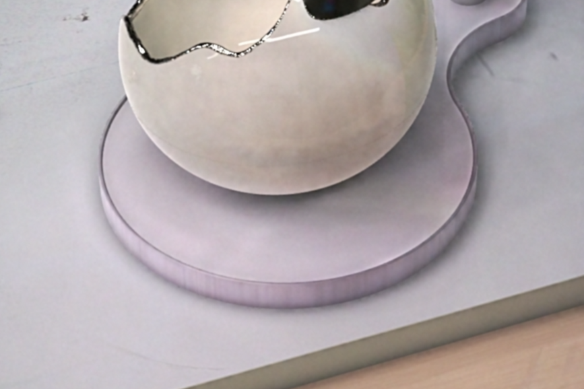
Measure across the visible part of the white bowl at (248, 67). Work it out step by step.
True span ≈ 13.0 cm
Edges: (120, 74), (433, 74)
Span in pixels = 433 − 120 = 313 px
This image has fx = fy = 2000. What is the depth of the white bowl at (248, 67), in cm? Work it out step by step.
Depth = focal length × true span / span in pixels = 2000 × 13.0 / 313 = 83.1 cm
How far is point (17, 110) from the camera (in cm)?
93.0
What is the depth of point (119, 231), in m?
0.860
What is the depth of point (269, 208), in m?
0.857
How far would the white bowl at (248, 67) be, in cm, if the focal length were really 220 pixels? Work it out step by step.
Depth = focal length × true span / span in pixels = 220 × 13.0 / 313 = 9.1 cm
